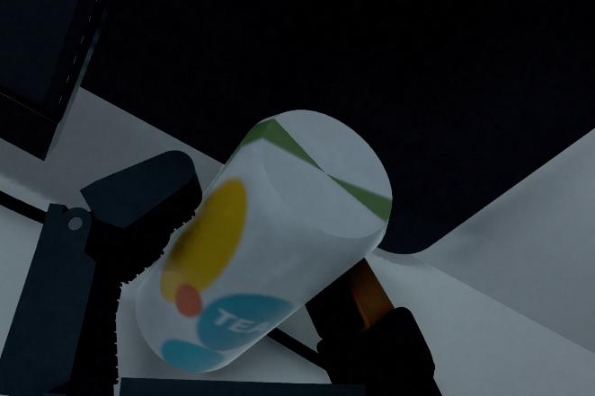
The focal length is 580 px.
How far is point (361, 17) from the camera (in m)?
0.26
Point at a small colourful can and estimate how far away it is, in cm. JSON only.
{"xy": [250, 233], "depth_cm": 16.8}
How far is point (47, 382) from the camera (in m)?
0.15
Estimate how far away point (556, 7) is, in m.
0.23
